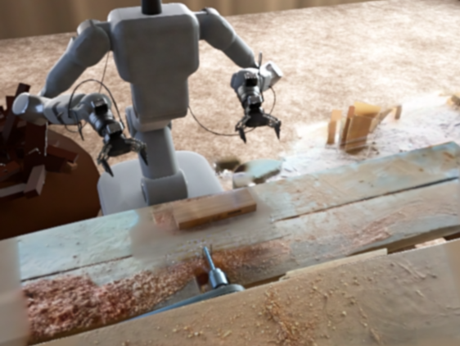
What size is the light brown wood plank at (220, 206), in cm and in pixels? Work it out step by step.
Actual span ~ 24.5 cm
Endpoints: (174, 218), (253, 198)
Span in the image = sqrt((253 - 174)**2 + (218 - 198)**2) = 81 px
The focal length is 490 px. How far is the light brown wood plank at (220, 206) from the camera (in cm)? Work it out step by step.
Depth = focal length * actual span / span in the image = 490 * 24.5 / 81 = 148.2 cm
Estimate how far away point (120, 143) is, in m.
1.442
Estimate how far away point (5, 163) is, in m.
2.536
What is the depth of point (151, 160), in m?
2.249
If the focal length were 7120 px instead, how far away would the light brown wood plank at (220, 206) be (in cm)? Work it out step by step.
Depth = focal length * actual span / span in the image = 7120 * 24.5 / 81 = 2153.6 cm
